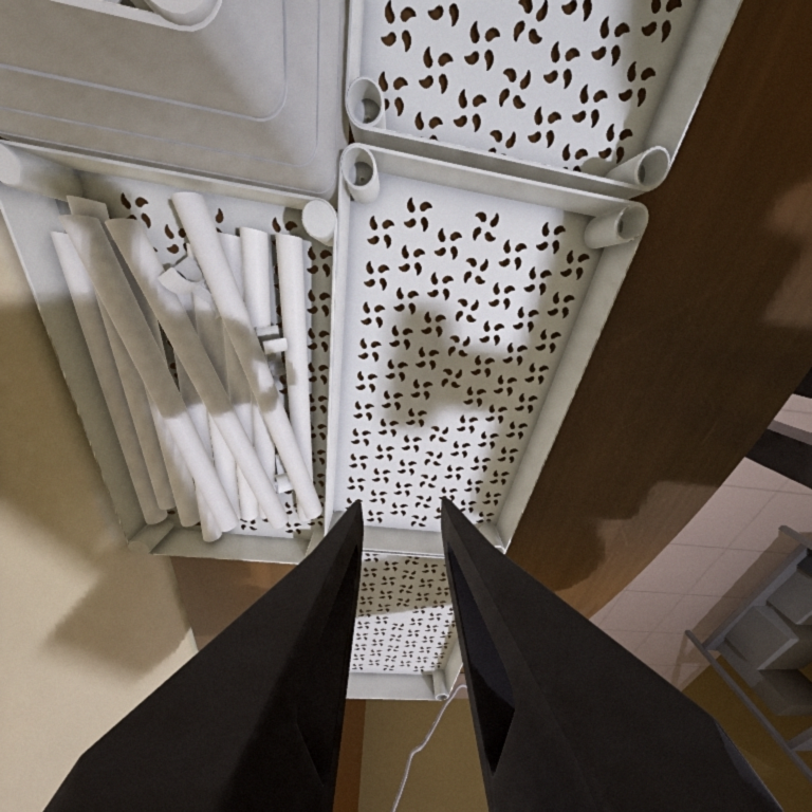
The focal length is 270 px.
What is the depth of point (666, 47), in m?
0.163
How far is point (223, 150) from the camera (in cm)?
12.3
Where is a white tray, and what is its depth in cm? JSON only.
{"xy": [699, 23], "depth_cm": 15.5}
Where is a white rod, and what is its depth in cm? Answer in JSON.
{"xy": [296, 469], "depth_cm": 23.9}
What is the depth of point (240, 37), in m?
0.069
